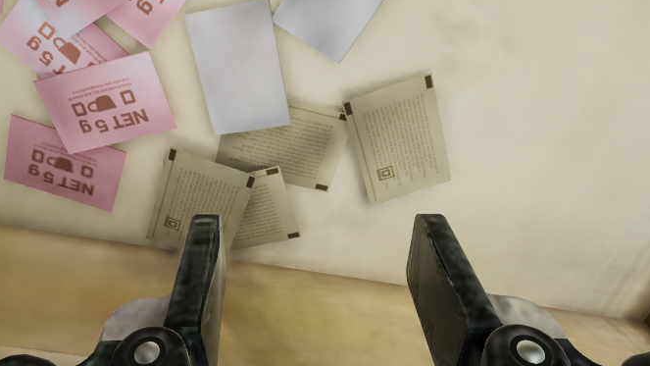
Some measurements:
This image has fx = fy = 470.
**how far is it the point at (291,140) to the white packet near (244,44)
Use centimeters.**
5.3 cm

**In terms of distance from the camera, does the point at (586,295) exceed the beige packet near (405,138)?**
Yes

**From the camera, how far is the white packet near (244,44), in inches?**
8.2 in

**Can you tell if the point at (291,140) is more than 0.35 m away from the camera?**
No

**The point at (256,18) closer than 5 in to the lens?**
No

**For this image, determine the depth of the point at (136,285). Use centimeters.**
23.5 cm

